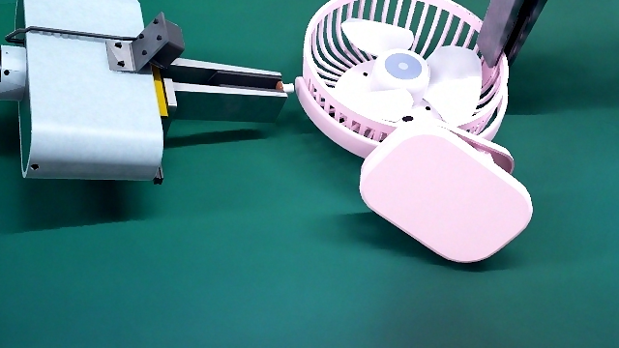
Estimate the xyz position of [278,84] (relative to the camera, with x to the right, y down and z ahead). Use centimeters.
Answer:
(-2.4, -6.7, 65.3)

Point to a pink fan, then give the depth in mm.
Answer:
(457, 195), 589 mm

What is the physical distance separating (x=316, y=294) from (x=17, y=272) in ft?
0.650

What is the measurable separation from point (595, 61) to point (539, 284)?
271mm

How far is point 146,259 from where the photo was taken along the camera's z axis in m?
0.591

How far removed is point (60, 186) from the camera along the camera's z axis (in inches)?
24.30

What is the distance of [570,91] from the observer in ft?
2.539

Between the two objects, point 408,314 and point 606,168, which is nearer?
point 408,314

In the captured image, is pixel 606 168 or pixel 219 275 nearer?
pixel 219 275

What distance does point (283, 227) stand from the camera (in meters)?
0.627

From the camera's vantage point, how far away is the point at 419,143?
56.6 centimetres

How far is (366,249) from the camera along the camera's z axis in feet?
2.057

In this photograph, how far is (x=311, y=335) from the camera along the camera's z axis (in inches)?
22.66

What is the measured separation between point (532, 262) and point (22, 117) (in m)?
0.375

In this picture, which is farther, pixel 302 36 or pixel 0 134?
pixel 302 36

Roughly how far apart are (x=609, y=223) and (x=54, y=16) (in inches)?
17.45

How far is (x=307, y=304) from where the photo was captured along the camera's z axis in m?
0.590

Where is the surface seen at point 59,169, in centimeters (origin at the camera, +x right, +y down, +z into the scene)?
(-15.7, -0.3, 54.6)
